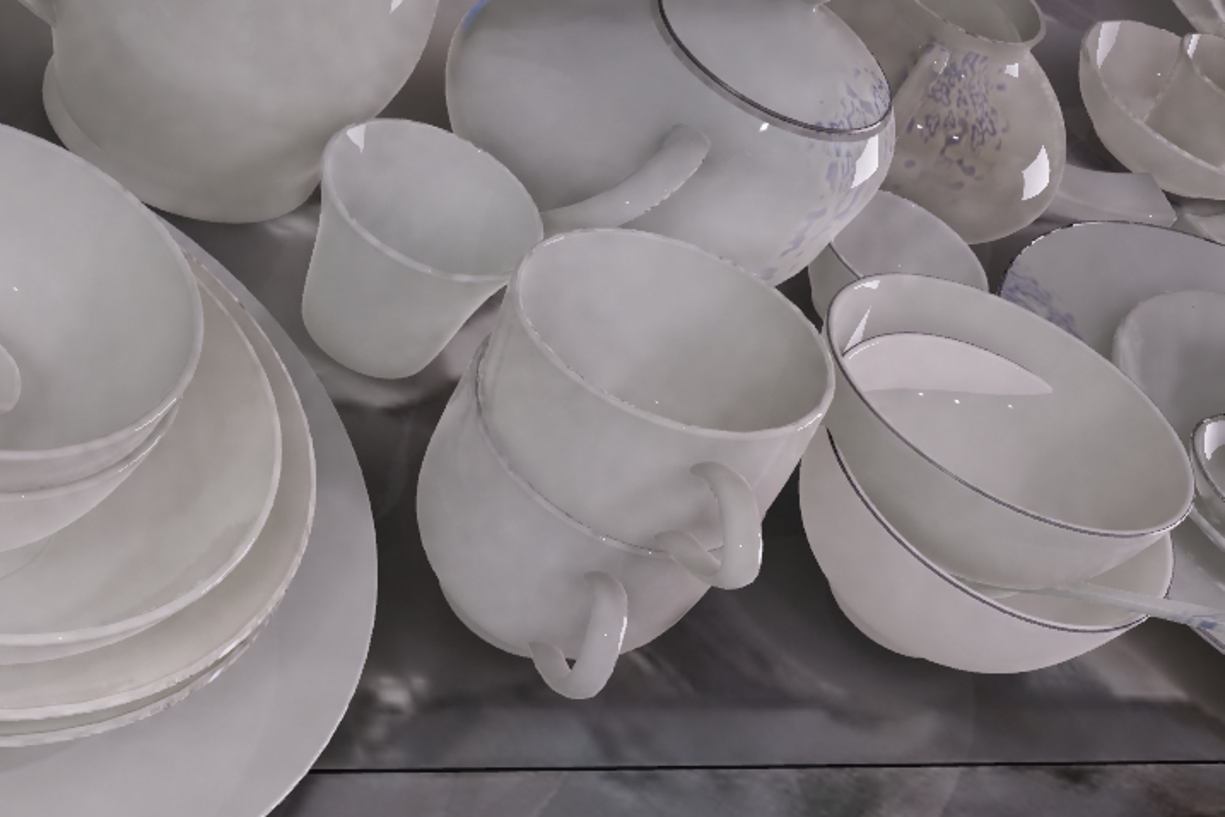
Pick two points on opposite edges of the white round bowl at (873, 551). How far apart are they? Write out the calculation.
True span ≈ 8.9 cm
Opposite edges: (799, 504), (1065, 660)
Apparent span = √((1065 − 799)² + (660 − 504)²) = 308 px
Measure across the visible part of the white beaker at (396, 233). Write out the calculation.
True span ≈ 7.9 cm
Opposite edges: (306, 324), (481, 148)
Apparent span = √((481 − 306)² + (324 − 148)²) = 248 px
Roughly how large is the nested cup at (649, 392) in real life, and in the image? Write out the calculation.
True span ≈ 8.5 cm
Opposite edges: (493, 325), (801, 457)
Apparent span = √((801 − 493)² + (457 − 325)²) = 335 px
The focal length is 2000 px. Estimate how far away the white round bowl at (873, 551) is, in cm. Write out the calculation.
Depth = focal length × true span / apparent span = 2000 × 8.9 / 308 = 57.8 cm
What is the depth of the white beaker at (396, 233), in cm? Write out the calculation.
Depth = focal length × true span / apparent span = 2000 × 7.9 / 248 = 63.7 cm
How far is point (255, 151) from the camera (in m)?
0.630
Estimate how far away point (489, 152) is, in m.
0.660
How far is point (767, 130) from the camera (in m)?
0.628
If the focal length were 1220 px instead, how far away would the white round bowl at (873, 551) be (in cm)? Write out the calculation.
Depth = focal length × true span / apparent span = 1220 × 8.9 / 308 = 35.3 cm
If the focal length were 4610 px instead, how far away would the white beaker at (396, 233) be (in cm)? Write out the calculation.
Depth = focal length × true span / apparent span = 4610 × 7.9 / 248 = 146.9 cm
